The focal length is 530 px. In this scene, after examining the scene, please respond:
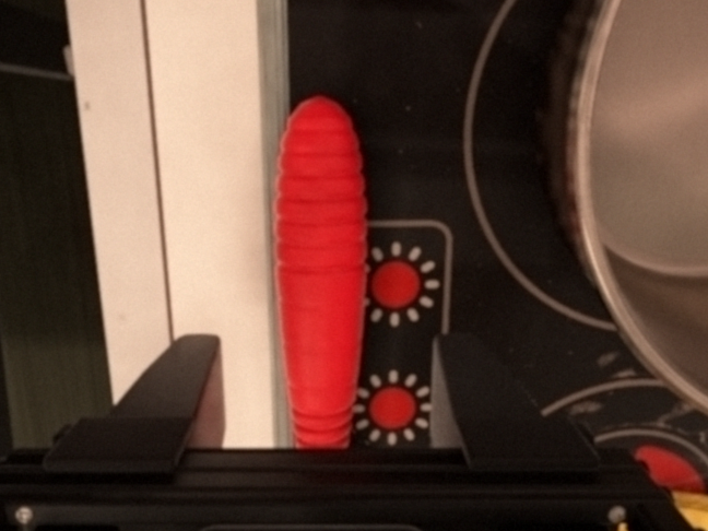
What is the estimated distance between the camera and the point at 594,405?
154mm

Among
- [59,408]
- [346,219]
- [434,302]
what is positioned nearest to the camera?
[346,219]

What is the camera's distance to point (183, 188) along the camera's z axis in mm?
135

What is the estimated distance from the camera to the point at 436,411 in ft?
0.372

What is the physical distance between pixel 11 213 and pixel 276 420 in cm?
64.6

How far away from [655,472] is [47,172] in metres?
0.684

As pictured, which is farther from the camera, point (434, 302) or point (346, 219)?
point (434, 302)

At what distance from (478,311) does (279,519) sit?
8.6 cm

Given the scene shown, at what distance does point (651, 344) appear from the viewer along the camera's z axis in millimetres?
90

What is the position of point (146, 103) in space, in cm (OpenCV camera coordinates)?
(-5.2, -4.1, 12.8)

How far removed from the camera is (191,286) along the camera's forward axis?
0.467 feet

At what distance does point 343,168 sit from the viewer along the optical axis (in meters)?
0.116

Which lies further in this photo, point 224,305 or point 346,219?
point 224,305

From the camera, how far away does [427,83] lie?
0.126 m

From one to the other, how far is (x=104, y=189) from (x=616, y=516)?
0.421 feet

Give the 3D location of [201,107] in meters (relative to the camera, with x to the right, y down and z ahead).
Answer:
(-0.038, -0.040, 0.130)

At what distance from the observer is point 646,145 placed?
13.1 centimetres
